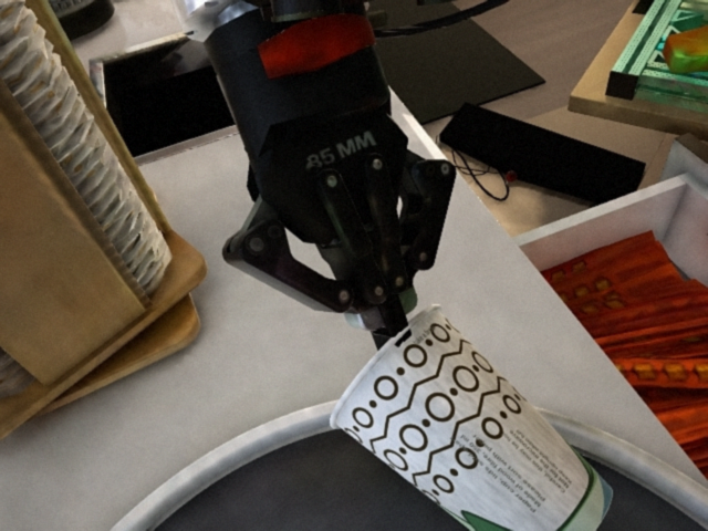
Q1. Determine the distance from the patterned paper cup seen at (x=435, y=444) to the red-orange packet seen at (x=678, y=306). Tell me briefly.
A1. Estimated: 16.2 inches.

Q2. How far is the red-orange packet seen at (x=678, y=306) from me, looking through this camera? Tell me briefly.
A2. The camera is 21.8 inches from the red-orange packet seen at (x=678, y=306).

Q3. Depth of the spot at pixel (x=520, y=303) from the viewer? Tell me briefly.
A3. Looks like 16.8 inches.

Q4. How far into the scene is the spot at pixel (x=443, y=511), counting from the camera? Tell me briefly.
A4. 12.3 inches.

Q5. how far away is the patterned paper cup seen at (x=435, y=444) from the camera in this shot
Tell me briefly.
A5. It's roughly 10.3 inches from the lens.

Q6. How far away does the spot at pixel (x=310, y=335) sit from the point where this was shot? Tell me briefly.
A6. 17.0 inches, roughly.

Q7. Compare the spot at pixel (x=555, y=394) with the spot at pixel (x=495, y=259): which one is closer to the camera? Tell me briefly.
A7. It's the spot at pixel (x=555, y=394).

Q8. How far off is the spot at pixel (x=158, y=214) from whoever took this picture? Tell me briefly.
A8. The depth is 18.5 inches.

